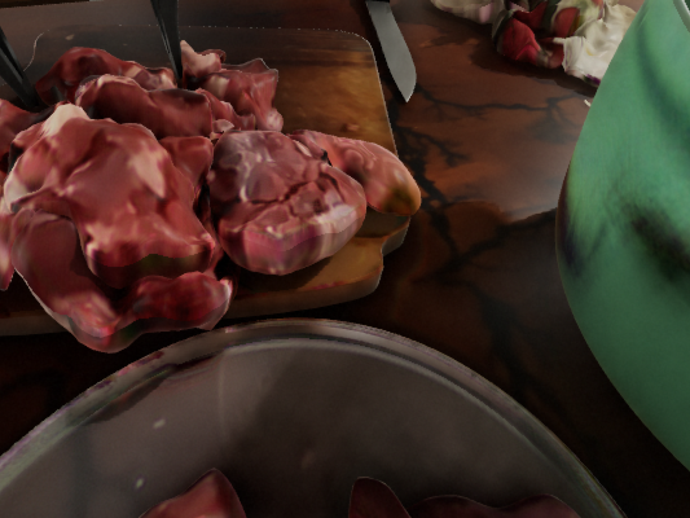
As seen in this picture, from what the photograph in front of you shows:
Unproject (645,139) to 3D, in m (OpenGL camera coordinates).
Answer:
(0.088, 0.035, -0.112)

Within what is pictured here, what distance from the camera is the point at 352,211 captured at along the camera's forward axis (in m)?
0.169

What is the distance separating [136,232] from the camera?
0.137 metres

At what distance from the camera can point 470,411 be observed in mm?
167

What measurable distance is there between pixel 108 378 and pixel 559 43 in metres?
0.414

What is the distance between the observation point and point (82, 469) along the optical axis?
143mm

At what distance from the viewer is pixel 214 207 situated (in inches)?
6.55

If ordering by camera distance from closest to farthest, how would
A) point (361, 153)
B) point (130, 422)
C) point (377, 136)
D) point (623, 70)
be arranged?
point (623, 70)
point (130, 422)
point (361, 153)
point (377, 136)

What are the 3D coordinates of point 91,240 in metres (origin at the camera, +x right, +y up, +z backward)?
(-0.092, 0.007, -0.133)

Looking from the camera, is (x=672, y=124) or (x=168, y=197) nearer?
(x=672, y=124)

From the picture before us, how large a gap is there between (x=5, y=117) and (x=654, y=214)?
0.247 meters

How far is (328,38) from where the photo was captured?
0.312 metres

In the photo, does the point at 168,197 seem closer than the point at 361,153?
Yes

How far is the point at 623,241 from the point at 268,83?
0.198 meters

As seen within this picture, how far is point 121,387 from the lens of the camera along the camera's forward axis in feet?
0.523

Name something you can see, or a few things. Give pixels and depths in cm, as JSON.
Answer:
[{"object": "knife", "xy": [403, 77], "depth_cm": 31.7}]

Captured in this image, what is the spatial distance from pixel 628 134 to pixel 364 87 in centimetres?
19.2

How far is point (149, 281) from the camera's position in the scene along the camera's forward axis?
0.460 feet
